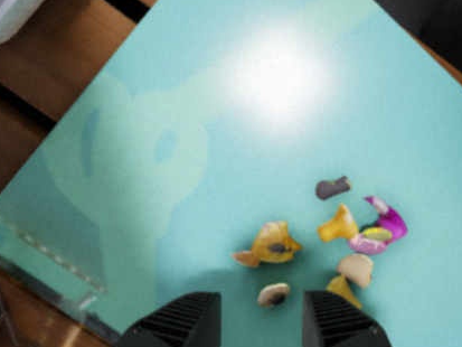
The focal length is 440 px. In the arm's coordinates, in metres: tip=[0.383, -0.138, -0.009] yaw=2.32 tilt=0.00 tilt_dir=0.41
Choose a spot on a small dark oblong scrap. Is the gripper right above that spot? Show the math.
Small dark oblong scrap: at (324, 186)
Spot straight below the gripper: (266, 279)
Offset right in the image ~ 0.030 m
Offset up in the image ~ 0.050 m
Image right, in the arm's axes = (cos(yaw), sin(yaw)) = (cos(2.32), sin(2.32)) = (-0.681, 0.732)
Image up, in the arm's axes = (-sin(yaw), cos(yaw)) = (-0.732, -0.681)
Move = offset right * image right + offset up * image up = 0.030 * (-0.681, 0.732) + 0.050 * (-0.732, -0.681) = (-0.057, -0.012) m
Goal = tip + move = (0.383, -0.138) + (-0.057, -0.012) = (0.326, -0.150) m
Length of the move = sqrt((-0.057)**2 + (-0.012)**2) = 0.058 m
Lined up (within 0.02 m)? 0.058 >= 0.02, so no
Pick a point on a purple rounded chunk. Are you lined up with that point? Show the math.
Purple rounded chunk: at (374, 241)
Spot straight below the gripper: (266, 279)
Offset right in the image ~ 0.054 m
Offset up in the image ~ 0.023 m
Image right, in the arm's axes = (cos(yaw), sin(yaw)) = (cos(2.32), sin(2.32)) = (-0.681, 0.732)
Image up, in the arm's axes = (-sin(yaw), cos(yaw)) = (-0.732, -0.681)
Move = offset right * image right + offset up * image up = 0.054 * (-0.681, 0.732) + 0.023 * (-0.732, -0.681) = (-0.054, 0.024) m
Goal = tip + move = (0.383, -0.138) + (-0.054, 0.024) = (0.329, -0.114) m
Length of the move = sqrt((-0.054)**2 + 0.024**2) = 0.059 m
Lined up (within 0.02 m)? 0.059 >= 0.02, so no
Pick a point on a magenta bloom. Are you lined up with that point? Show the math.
Magenta bloom: at (398, 225)
Spot straight below the gripper: (266, 279)
Offset right in the image ~ 0.066 m
Offset up in the image ~ 0.031 m
Image right, in the arm's axes = (cos(yaw), sin(yaw)) = (cos(2.32), sin(2.32)) = (-0.681, 0.732)
Image up, in the arm's axes = (-sin(yaw), cos(yaw)) = (-0.732, -0.681)
Move = offset right * image right + offset up * image up = 0.066 * (-0.681, 0.732) + 0.031 * (-0.732, -0.681) = (-0.068, 0.027) m
Goal = tip + move = (0.383, -0.138) + (-0.068, 0.027) = (0.315, -0.111) m
Length of the move = sqrt((-0.068)**2 + 0.027**2) = 0.073 m
Lined up (within 0.02 m)? 0.073 >= 0.02, so no
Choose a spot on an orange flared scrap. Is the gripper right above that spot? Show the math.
Orange flared scrap: at (327, 233)
Spot straight below the gripper: (266, 279)
Offset right in the image ~ 0.031 m
Offset up in the image ~ 0.027 m
Image right, in the arm's axes = (cos(yaw), sin(yaw)) = (cos(2.32), sin(2.32)) = (-0.681, 0.732)
Image up, in the arm's axes = (-sin(yaw), cos(yaw)) = (-0.732, -0.681)
Move = offset right * image right + offset up * image up = 0.031 * (-0.681, 0.732) + 0.027 * (-0.732, -0.681) = (-0.041, 0.004) m
Goal = tip + move = (0.383, -0.138) + (-0.041, 0.004) = (0.342, -0.134) m
Length of the move = sqrt((-0.041)**2 + 0.004**2) = 0.041 m
Lined up (within 0.02 m)? 0.041 >= 0.02, so no
